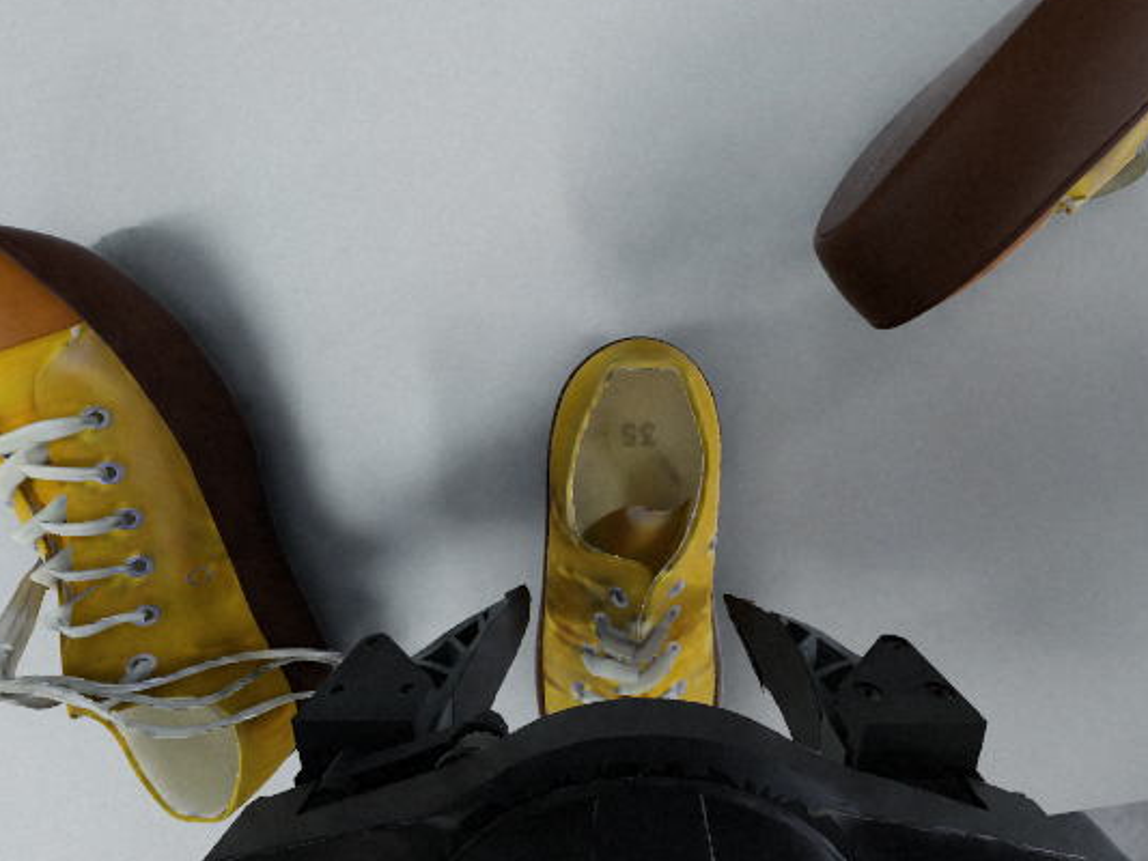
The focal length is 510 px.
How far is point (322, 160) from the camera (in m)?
0.193
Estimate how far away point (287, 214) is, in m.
0.199
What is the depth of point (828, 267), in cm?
15.2
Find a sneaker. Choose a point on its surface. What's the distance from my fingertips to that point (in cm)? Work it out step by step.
Where the fingertips would meet: pixel (629, 602), depth ≈ 19.8 cm
Sneaker: pixel (658, 498), depth ≈ 21.2 cm
Forward = object depth - fingertip depth = 21.2 - 19.8 = 1.4 cm
Right of the fingertips ≈ 1.2 cm
Down from the fingertips ≈ -3.8 cm
Distance = sqrt(forward^2 + right^2 + down^2) = sqrt(1.4^2 + 1.2^2 + (-3.8)^2) = 4.2 cm
